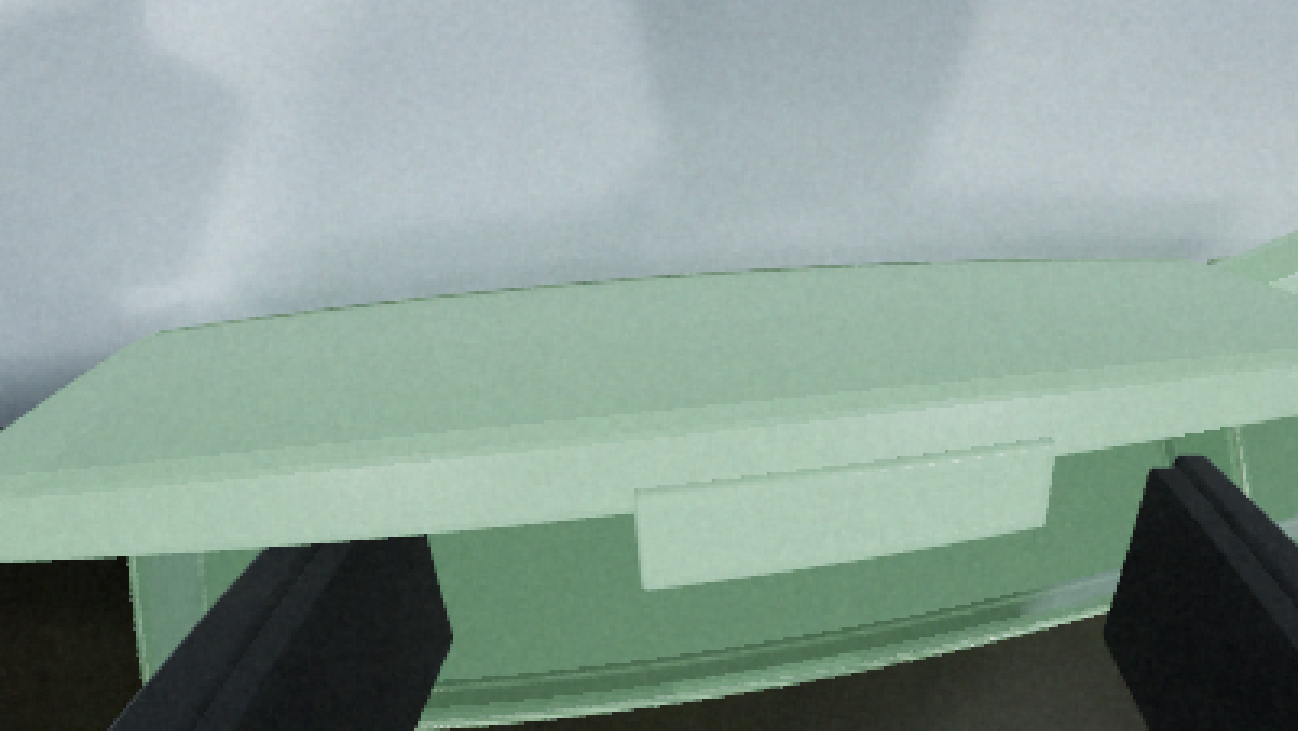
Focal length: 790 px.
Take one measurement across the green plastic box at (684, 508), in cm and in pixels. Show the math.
True size ≈ 5.8 cm
Opposite edges: (661, 275), (703, 698)
Size in pixels = √((703 − 661)² + (698 − 275)²) = 425 px
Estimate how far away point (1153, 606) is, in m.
0.069
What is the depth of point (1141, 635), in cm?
7.1
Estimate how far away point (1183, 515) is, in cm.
6.5
